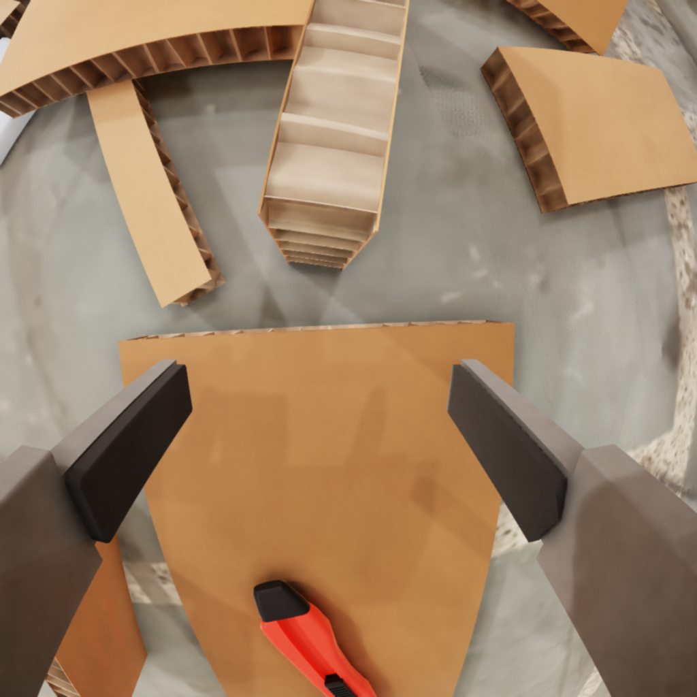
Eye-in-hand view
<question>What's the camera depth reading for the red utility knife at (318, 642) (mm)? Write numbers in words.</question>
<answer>One hundred forty-nine millimetres.</answer>
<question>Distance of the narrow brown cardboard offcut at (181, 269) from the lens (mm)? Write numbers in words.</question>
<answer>One hundred thirty-seven millimetres.</answer>
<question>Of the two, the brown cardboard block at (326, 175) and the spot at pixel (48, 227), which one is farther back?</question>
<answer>The spot at pixel (48, 227).</answer>
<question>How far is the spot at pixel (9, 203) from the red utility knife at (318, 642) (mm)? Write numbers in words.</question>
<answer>Three hundred twenty millimetres.</answer>
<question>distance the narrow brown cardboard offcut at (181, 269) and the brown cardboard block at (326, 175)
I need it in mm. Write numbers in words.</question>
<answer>Ninety-two millimetres.</answer>
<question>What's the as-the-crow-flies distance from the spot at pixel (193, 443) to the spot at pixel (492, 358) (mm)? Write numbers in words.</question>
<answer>One hundred forty millimetres.</answer>
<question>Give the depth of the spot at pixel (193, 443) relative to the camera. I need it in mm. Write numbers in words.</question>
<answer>One hundred forty-six millimetres.</answer>
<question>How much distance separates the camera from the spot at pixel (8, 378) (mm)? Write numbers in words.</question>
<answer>One hundred fifty-five millimetres.</answer>
